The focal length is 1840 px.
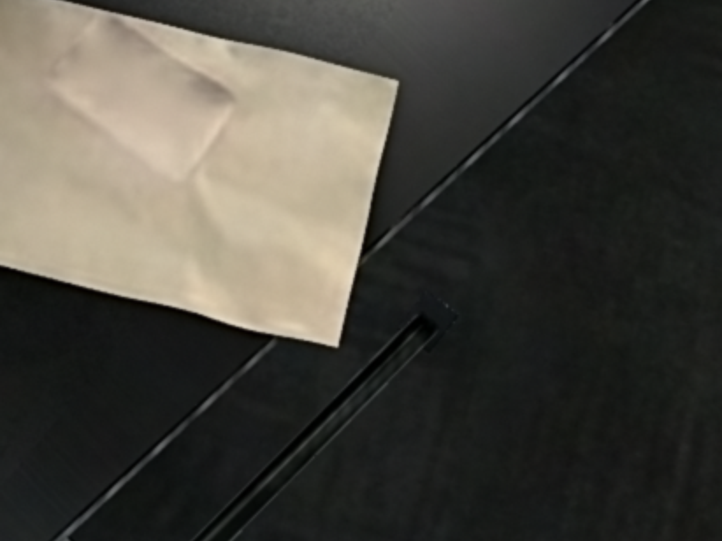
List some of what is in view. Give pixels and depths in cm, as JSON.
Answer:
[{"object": "brown paper", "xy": [25, 171], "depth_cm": 66.6}]

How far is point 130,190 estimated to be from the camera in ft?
2.19

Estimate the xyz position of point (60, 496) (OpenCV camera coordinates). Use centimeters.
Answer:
(-10.5, 7.9, 63.8)

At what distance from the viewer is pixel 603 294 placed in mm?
1699

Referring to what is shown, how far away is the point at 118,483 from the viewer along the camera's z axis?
646mm

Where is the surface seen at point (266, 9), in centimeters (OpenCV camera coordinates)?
(-3.6, -9.9, 69.6)

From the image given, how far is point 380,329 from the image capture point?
5.482 feet

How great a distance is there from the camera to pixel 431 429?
165.0 centimetres

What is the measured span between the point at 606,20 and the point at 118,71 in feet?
0.62

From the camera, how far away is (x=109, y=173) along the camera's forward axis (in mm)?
670

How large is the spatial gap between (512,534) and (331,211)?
100.1cm

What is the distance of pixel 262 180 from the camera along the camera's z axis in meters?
0.67

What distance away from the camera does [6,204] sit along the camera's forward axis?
662 millimetres
